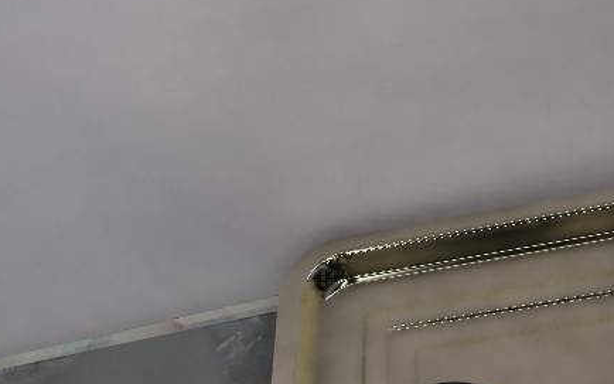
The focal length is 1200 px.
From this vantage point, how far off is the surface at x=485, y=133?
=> About 57.8 centimeters
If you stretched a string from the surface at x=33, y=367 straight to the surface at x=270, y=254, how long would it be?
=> About 14.2 centimeters
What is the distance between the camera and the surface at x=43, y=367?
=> About 65.3 centimeters
